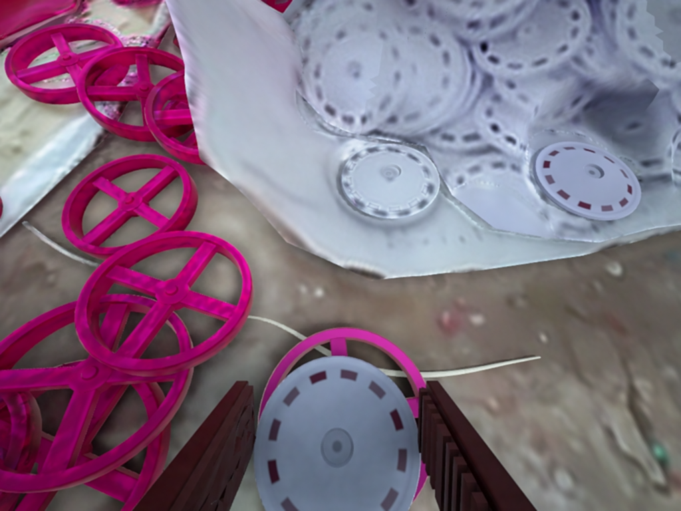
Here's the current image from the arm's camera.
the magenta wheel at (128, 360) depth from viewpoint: 9 centimetres.
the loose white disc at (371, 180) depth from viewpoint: 14 centimetres.
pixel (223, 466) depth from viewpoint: 6 centimetres.
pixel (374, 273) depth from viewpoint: 11 centimetres.
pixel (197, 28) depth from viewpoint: 7 centimetres.
